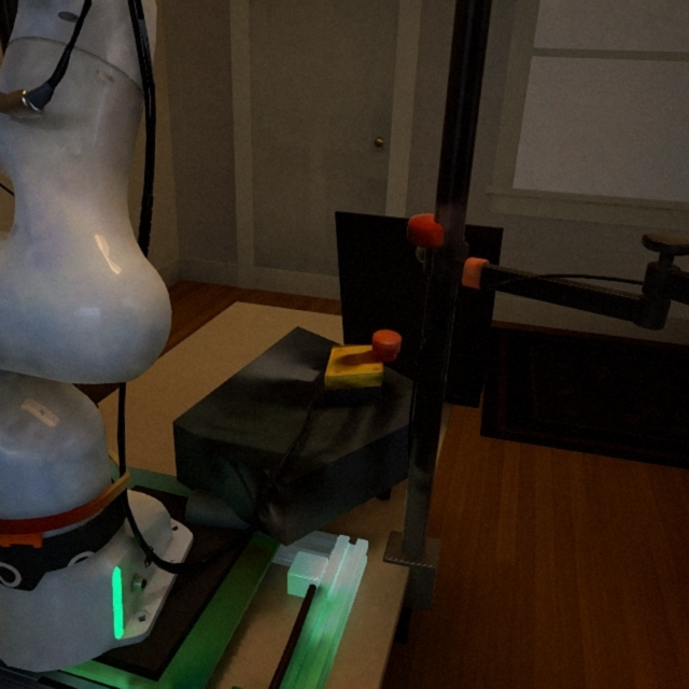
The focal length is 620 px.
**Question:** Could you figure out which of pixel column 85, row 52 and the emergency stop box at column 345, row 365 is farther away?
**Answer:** the emergency stop box at column 345, row 365

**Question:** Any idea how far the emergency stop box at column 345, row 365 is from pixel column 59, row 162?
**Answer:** about 46.4 centimetres

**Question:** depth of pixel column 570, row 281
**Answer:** about 56.5 centimetres

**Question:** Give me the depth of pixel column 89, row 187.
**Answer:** about 46.8 centimetres

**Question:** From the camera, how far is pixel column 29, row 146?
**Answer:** about 45.4 centimetres

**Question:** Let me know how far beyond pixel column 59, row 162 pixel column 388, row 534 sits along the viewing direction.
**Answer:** about 38.1 centimetres

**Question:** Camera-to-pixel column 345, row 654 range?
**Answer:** about 66.4 centimetres

